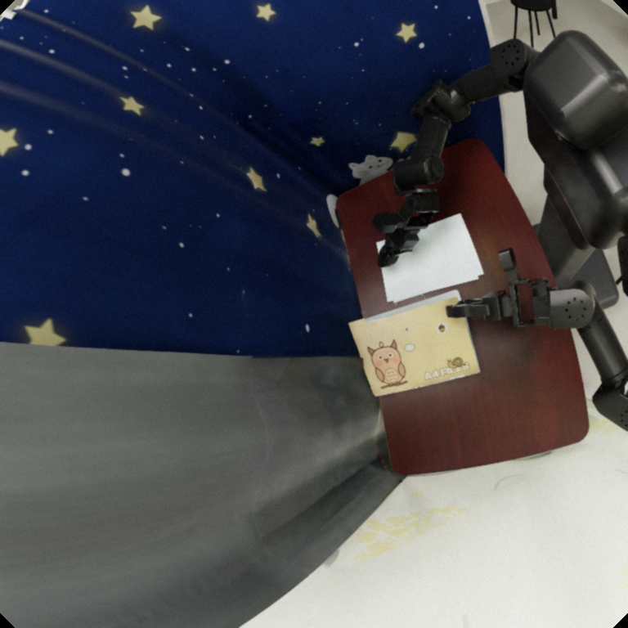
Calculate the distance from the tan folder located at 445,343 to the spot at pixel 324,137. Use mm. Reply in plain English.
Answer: Straight line: 670 millimeters.
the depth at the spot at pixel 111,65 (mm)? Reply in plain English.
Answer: Depth: 330 millimeters.
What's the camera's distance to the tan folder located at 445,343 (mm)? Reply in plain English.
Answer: I'd estimate 737 millimeters.
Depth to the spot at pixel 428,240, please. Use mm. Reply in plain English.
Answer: About 854 millimeters from the camera.
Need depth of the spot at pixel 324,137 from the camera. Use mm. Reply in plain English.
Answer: It's about 762 millimeters away.
